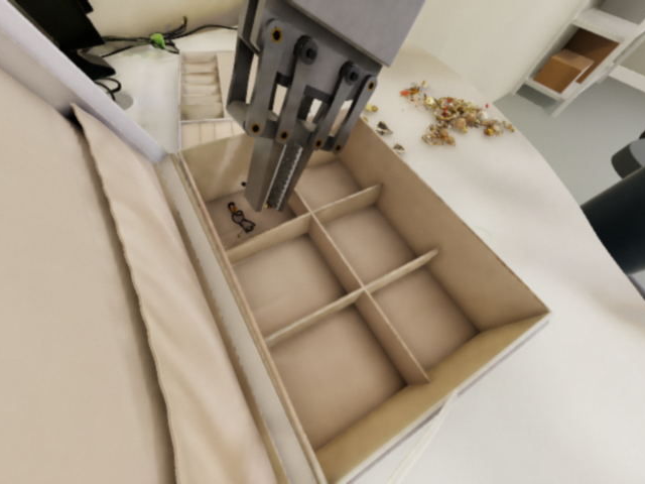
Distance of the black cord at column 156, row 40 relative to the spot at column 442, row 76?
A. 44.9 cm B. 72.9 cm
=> A.
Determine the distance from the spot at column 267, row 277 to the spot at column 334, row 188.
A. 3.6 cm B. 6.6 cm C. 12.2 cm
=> C.
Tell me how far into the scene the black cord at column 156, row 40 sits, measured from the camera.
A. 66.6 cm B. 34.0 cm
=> B.
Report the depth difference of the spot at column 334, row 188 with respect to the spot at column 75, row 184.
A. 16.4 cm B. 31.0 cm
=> A.
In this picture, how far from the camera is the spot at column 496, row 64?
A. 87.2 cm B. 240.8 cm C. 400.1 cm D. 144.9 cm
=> D.
